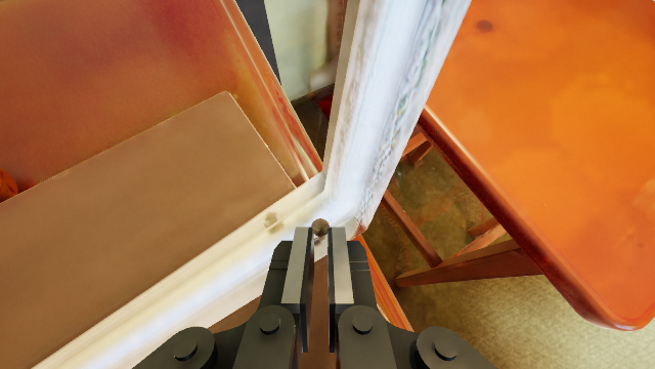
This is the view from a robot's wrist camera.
In terms of distance to the camera, between pixel (x=172, y=104) and pixel (x=650, y=42) the larger belongs to pixel (x=650, y=42).
In terms of distance to the camera, between pixel (x=337, y=316) and pixel (x=255, y=284) the larger belongs to pixel (x=255, y=284).
In terms of distance to the camera, between pixel (x=239, y=133) and pixel (x=430, y=288) the larger belongs to pixel (x=430, y=288).
As the crow flies, pixel (x=650, y=42) to pixel (x=430, y=288) is 30.1 in.
